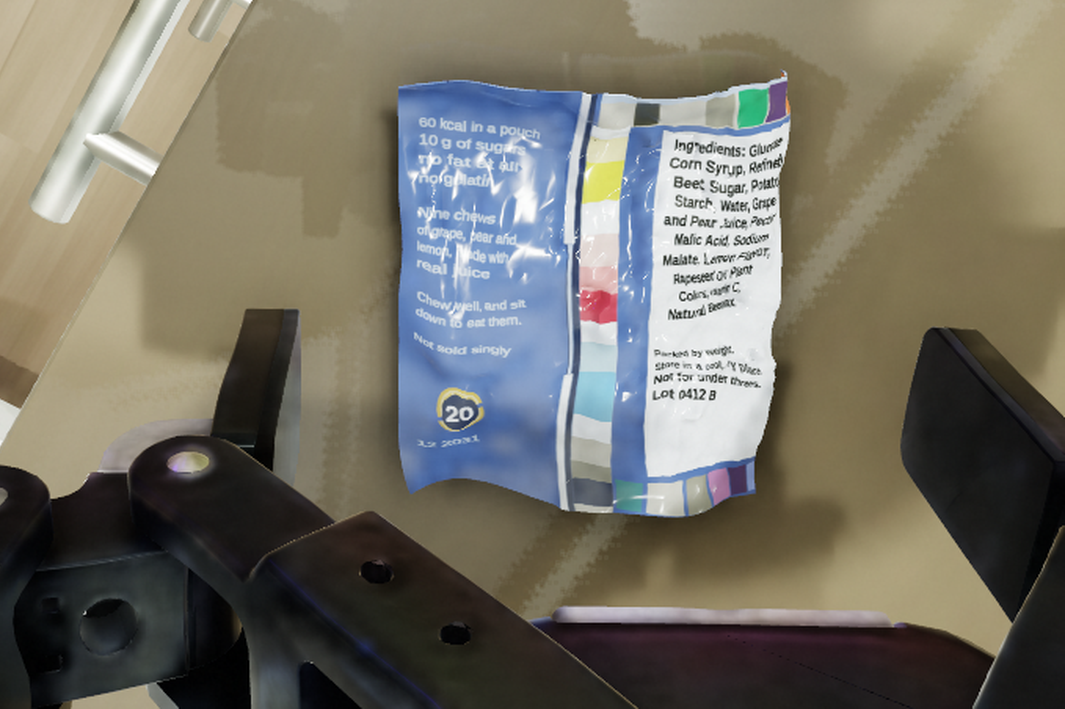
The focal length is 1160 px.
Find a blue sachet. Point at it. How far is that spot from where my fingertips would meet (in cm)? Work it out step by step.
Where the fingertips would meet: at (594, 335), depth ≈ 17.4 cm
Blue sachet: at (552, 355), depth ≈ 19.2 cm
Forward = object depth − fingertip depth = 19.2 − 17.4 = 1.8 cm
Right of the fingertips ≈ -0.5 cm
Down from the fingertips ≈ 0.5 cm
Distance = √(forward² + right² + down²) = √(1.8² + (-0.5)² + 0.5²) = 1.9 cm
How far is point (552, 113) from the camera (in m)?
0.179
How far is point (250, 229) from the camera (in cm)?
19.4
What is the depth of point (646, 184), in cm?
18.2
